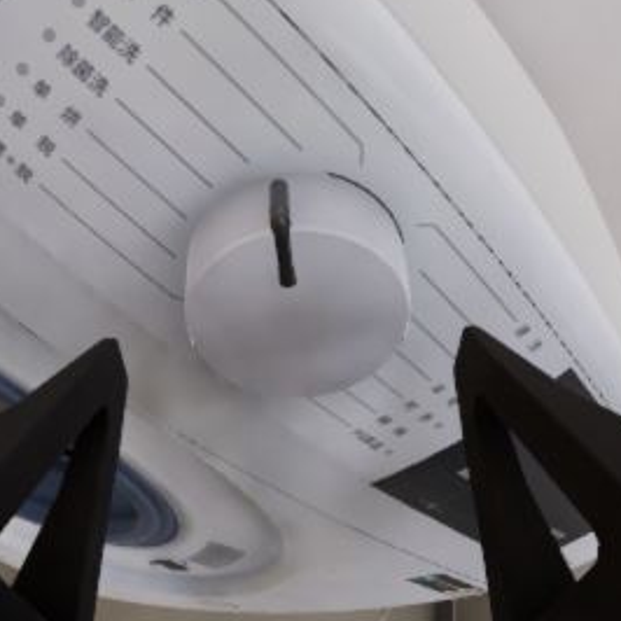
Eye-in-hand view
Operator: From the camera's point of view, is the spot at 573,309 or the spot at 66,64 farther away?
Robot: It's the spot at 573,309.
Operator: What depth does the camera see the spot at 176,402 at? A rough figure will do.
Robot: Roughly 7 inches.
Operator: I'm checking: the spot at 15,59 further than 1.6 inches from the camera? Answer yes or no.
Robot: yes
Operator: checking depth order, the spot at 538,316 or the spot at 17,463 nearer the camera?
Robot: The spot at 17,463 is closer to the camera.
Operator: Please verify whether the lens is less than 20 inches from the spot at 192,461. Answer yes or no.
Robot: yes
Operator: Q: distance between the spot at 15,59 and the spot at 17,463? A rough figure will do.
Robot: I get 3 inches.
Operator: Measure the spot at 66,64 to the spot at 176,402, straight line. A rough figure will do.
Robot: It's about 4 inches.
